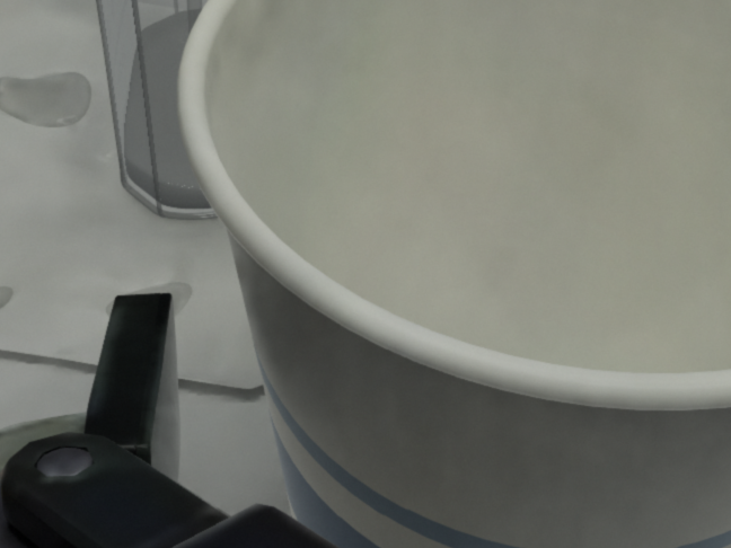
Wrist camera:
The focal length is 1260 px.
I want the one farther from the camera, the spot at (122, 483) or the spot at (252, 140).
spot at (252, 140)
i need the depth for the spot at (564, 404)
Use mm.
114
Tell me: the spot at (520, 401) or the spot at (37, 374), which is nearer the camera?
spot at (520, 401)
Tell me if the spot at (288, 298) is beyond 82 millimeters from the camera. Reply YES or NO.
YES
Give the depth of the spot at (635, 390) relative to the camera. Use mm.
108
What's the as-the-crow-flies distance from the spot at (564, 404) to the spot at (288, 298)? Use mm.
30
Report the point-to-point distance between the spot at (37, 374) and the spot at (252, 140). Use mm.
114
